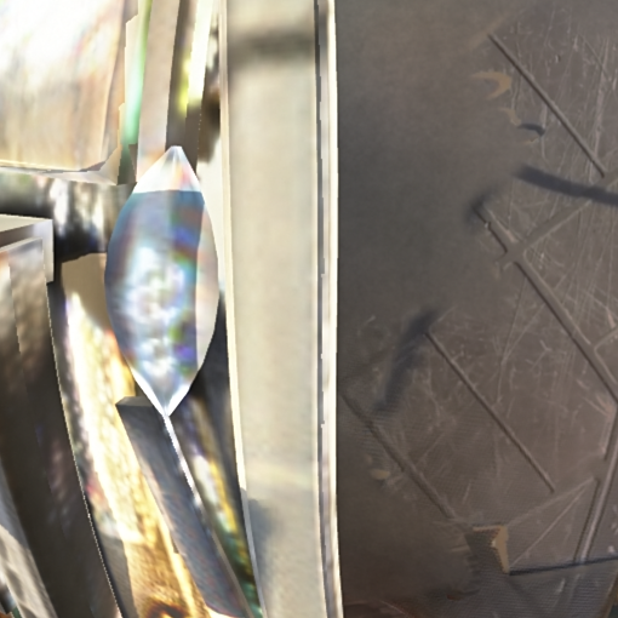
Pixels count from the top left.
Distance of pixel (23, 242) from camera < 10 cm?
Yes
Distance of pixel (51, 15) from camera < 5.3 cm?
No
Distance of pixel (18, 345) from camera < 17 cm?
Yes
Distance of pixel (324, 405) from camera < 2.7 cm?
No
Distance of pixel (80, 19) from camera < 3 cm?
No
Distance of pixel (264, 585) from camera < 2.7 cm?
No
